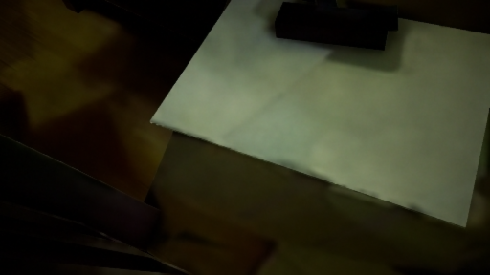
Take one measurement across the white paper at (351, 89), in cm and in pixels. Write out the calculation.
Real size ≈ 30.1 cm
Edge pixels: (204, 40), (484, 134)
Size in the image = √((484 − 204)² + (134 − 40)²) = 295 px
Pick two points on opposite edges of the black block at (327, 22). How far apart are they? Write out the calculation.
Real size ≈ 12.7 cm
Edge pixels: (275, 18), (397, 28)
Size in the image = √((397 − 275)² + (28 − 18)²) = 122 px
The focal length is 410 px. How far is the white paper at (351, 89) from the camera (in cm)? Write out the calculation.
Depth = focal length × real size ÷ size in the image = 410 × 30.1 ÷ 295 = 41.8 cm
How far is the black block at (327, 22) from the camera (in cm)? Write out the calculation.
Depth = focal length × real size ÷ size in the image = 410 × 12.7 ÷ 122 = 42.7 cm
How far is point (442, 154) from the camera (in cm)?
35.8
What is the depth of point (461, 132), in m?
0.367
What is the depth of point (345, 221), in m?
0.341
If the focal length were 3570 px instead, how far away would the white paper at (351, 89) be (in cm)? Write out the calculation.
Depth = focal length × real size ÷ size in the image = 3570 × 30.1 ÷ 295 = 364.3 cm
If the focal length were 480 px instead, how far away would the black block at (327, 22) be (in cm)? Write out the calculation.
Depth = focal length × real size ÷ size in the image = 480 × 12.7 ÷ 122 = 50.0 cm
